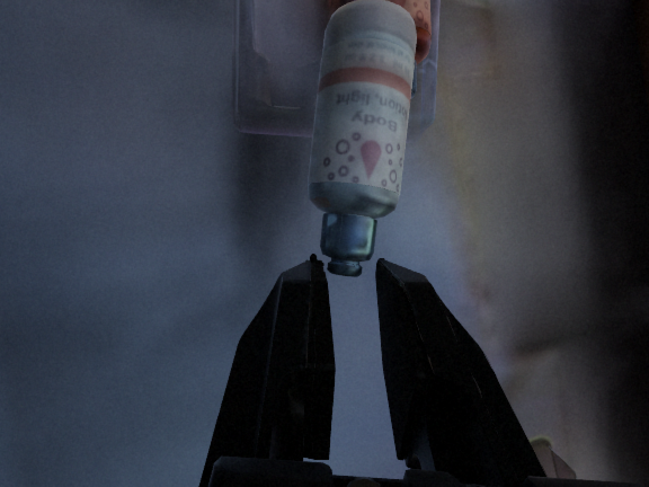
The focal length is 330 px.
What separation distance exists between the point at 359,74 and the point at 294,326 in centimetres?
7.0

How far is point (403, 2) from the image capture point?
0.12m

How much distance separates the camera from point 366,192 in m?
0.09

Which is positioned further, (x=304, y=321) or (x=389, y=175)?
(x=389, y=175)

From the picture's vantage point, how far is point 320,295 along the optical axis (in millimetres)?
72

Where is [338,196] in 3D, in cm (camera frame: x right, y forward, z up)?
(0.4, 9.4, 1.3)

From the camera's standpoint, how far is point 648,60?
180mm

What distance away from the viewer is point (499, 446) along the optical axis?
1.80 inches

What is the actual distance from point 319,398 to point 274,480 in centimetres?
3.5

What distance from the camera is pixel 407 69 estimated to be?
3.85 inches

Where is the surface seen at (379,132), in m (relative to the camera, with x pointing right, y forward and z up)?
(0.015, 0.093, 0.030)

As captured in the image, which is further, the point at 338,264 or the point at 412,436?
the point at 338,264

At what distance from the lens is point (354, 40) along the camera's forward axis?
93mm

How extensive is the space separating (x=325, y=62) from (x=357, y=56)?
1.2 cm

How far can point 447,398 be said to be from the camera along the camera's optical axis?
56 millimetres

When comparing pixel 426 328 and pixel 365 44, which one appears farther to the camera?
pixel 365 44
